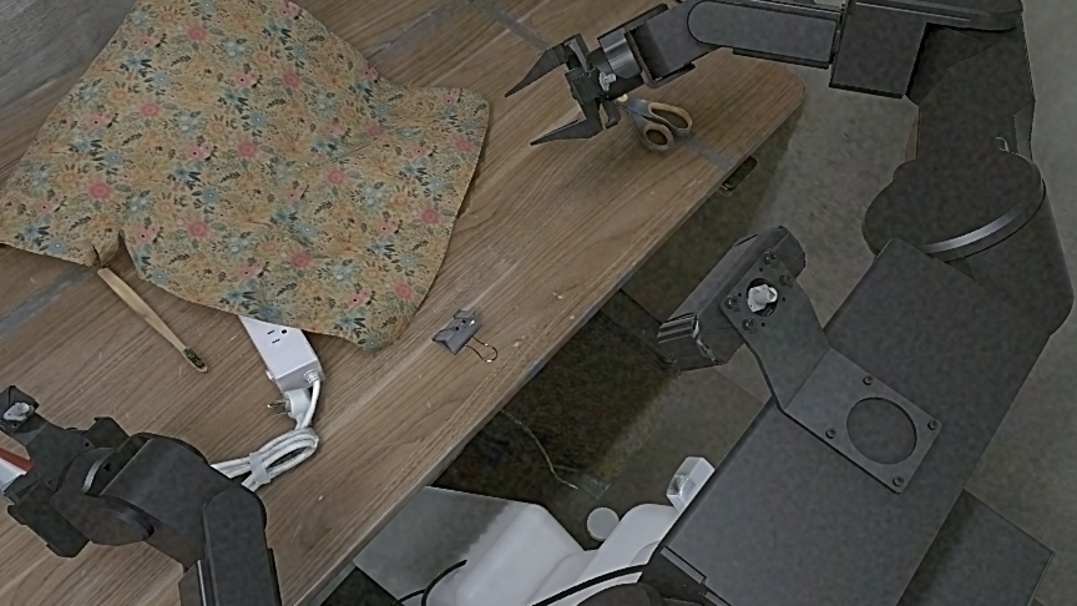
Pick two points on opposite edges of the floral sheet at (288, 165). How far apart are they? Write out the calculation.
Real size ≈ 46.3 cm
Edge pixels: (71, 89), (453, 224)
Size in pixels = sqrt((453 - 71)^2 + (224 - 89)^2) = 405 px
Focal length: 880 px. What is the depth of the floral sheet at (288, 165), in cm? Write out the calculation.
Depth = focal length * real size / size in pixels = 880 * 46.3 / 405 = 100.6 cm
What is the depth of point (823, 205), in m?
1.481
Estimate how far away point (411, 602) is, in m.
1.601
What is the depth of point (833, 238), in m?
1.520
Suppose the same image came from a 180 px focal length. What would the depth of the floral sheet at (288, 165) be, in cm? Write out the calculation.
Depth = focal length * real size / size in pixels = 180 * 46.3 / 405 = 20.6 cm
